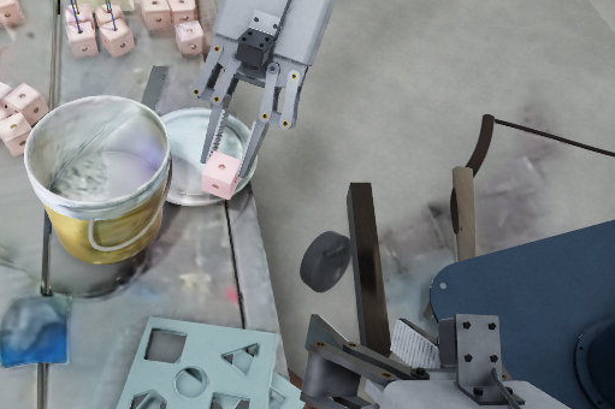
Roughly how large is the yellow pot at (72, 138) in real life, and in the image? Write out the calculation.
Real span ≈ 15.8 cm
Opposite edges: (71, 101), (145, 248)
Span in the image = √((145 - 71)² + (248 - 101)²) = 165 px
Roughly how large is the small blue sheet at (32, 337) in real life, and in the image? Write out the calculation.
Real span ≈ 6.6 cm
Opposite edges: (31, 363), (35, 294)
Span in the image = √((35 - 31)² + (363 - 294)²) = 69 px
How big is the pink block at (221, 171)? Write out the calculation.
Real span ≈ 4.0 cm
Opposite edges: (213, 194), (228, 155)
Span in the image = √((228 - 213)² + (194 - 155)²) = 42 px
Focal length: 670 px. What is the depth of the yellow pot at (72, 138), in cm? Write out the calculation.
Depth = focal length · real span / span in the image = 670 · 15.8 / 165 = 64.2 cm
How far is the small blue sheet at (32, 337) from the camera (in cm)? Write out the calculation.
Depth = focal length · real span / span in the image = 670 · 6.6 / 69 = 64.1 cm
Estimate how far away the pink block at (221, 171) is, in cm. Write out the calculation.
Depth = focal length · real span / span in the image = 670 · 4.0 / 42 = 63.8 cm
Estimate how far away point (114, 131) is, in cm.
65.9
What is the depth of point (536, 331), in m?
1.098
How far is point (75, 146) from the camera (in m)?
0.655
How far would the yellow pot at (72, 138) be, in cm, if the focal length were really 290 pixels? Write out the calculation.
Depth = focal length · real span / span in the image = 290 · 15.8 / 165 = 27.8 cm
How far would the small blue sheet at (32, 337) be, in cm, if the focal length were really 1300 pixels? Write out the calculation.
Depth = focal length · real span / span in the image = 1300 · 6.6 / 69 = 124.3 cm
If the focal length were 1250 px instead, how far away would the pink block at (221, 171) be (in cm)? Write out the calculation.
Depth = focal length · real span / span in the image = 1250 · 4.0 / 42 = 119.0 cm
